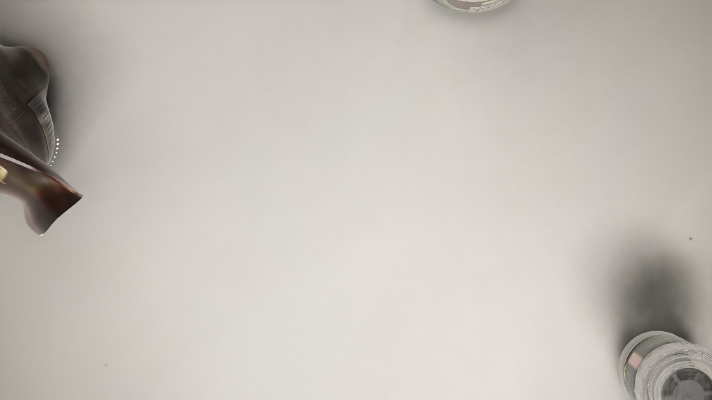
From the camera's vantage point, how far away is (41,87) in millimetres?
946

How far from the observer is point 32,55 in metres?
0.96

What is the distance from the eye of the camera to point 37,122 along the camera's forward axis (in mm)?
919

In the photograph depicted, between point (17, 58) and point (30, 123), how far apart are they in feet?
0.16

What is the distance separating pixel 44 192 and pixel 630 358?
12.36 inches

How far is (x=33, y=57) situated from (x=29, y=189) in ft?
0.48

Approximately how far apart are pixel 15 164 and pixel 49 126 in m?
0.12

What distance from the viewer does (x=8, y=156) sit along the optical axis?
786 mm

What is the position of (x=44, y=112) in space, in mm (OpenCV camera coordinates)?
(-169, -47, 930)

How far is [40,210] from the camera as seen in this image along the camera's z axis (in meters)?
0.83

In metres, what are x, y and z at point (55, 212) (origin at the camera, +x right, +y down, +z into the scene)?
(-0.144, 0.006, 0.824)

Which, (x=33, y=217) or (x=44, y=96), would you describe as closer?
(x=33, y=217)

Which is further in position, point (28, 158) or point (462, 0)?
point (462, 0)

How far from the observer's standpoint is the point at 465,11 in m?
0.94

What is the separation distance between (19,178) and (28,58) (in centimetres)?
14.4

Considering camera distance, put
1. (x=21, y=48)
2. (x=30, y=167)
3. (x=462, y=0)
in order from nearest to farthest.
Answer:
(x=30, y=167), (x=462, y=0), (x=21, y=48)

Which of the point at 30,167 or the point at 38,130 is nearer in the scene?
the point at 30,167

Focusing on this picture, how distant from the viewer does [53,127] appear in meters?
0.94

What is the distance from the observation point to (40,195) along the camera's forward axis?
825mm

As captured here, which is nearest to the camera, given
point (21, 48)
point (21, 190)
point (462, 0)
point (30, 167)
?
point (30, 167)

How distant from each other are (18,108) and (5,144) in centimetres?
12.5

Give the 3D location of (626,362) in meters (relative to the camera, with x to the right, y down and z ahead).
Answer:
(0.143, 0.086, 0.909)

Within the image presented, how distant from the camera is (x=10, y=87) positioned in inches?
36.11
